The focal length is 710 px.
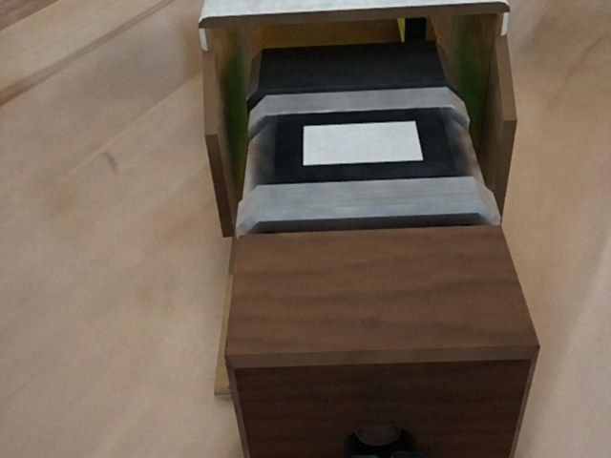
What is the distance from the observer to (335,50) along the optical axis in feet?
0.495

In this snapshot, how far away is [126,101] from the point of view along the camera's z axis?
23.0 cm

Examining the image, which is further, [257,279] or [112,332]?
[112,332]

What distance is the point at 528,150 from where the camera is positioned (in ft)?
0.647

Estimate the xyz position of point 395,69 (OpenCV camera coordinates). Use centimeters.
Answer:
(1.8, -3.2, 14.3)

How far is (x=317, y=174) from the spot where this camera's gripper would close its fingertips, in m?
0.050

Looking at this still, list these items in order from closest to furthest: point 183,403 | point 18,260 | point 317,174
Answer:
point 317,174 < point 183,403 < point 18,260

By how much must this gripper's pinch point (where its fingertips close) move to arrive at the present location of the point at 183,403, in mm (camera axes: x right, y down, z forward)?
(-35, -5, 34)

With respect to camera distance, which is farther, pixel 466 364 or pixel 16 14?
pixel 16 14

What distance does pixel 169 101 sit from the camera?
0.751 ft

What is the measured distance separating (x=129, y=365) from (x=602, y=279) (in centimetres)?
10.5

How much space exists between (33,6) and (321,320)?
0.255 meters

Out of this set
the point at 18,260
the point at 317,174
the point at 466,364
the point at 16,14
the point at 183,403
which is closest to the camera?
the point at 466,364

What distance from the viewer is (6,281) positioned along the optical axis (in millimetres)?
168

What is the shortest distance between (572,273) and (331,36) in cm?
7.8

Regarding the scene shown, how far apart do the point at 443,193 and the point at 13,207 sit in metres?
0.127

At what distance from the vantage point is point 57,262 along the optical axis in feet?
0.565

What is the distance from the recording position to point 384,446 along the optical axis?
0.107m

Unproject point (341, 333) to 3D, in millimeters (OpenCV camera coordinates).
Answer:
(5, 14, 92)

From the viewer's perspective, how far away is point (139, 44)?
0.861 feet

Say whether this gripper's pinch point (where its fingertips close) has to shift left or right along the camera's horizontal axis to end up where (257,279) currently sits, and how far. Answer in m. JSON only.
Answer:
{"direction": "left", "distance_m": 0.018}

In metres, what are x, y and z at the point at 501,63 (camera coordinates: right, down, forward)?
(0.039, -0.033, 0.141)

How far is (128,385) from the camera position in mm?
143

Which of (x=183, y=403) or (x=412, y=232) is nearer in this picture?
(x=412, y=232)

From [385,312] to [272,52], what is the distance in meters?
0.077
